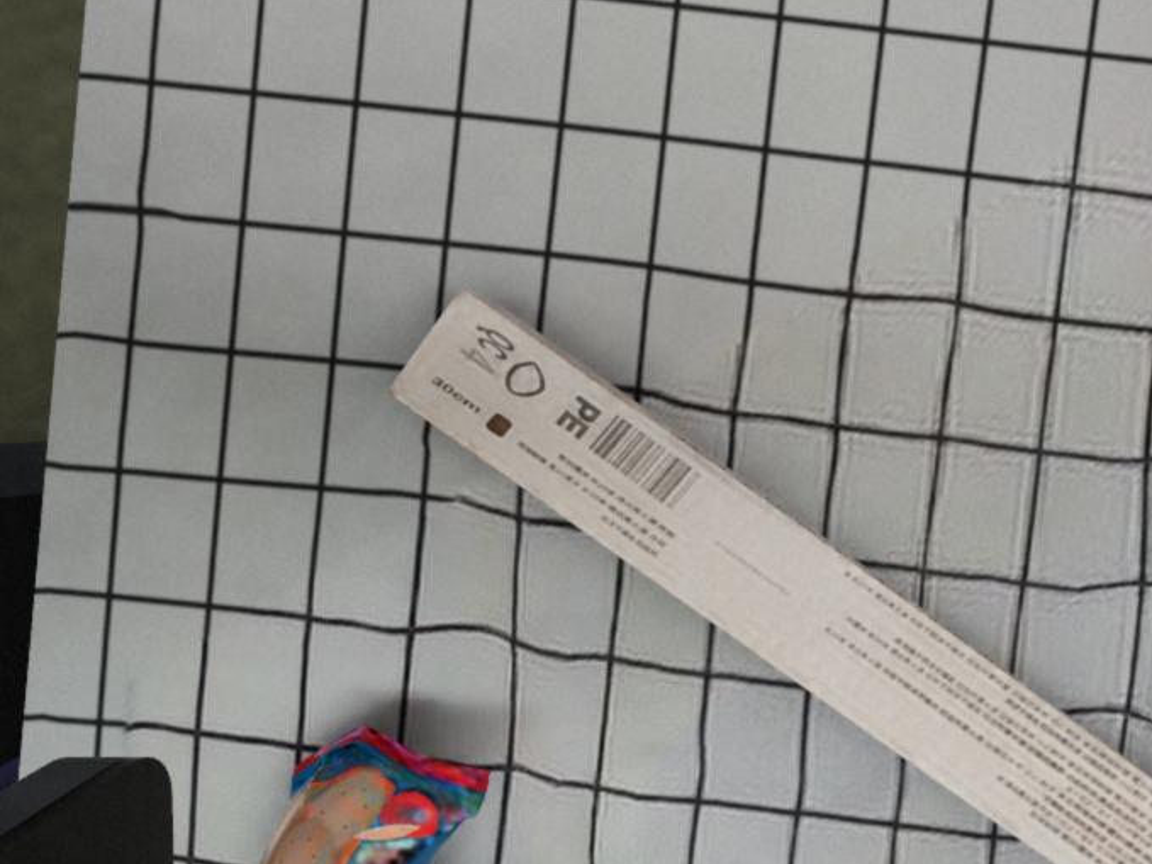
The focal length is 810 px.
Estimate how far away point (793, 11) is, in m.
0.29
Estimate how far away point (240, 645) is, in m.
0.30
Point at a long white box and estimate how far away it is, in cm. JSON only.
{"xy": [480, 398], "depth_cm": 25.9}
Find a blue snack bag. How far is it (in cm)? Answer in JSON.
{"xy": [353, 847], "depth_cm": 25.8}
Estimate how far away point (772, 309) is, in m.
0.30
